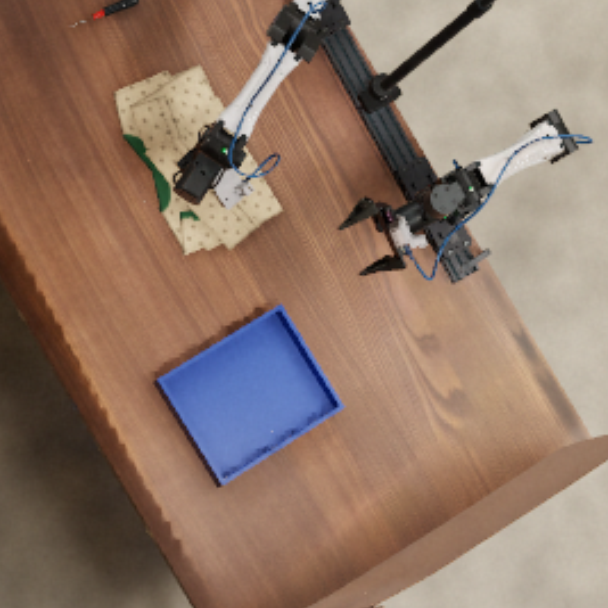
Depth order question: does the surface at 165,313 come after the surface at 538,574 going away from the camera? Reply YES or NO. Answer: NO
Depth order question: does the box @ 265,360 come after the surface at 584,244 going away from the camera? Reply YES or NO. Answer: NO
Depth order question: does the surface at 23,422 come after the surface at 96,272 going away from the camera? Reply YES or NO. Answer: YES
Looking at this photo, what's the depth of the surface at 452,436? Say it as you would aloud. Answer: Four hundred forty-one centimetres
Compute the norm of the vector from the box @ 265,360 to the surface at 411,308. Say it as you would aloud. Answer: Thirty-two centimetres
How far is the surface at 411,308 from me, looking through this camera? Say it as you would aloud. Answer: Four hundred forty-four centimetres
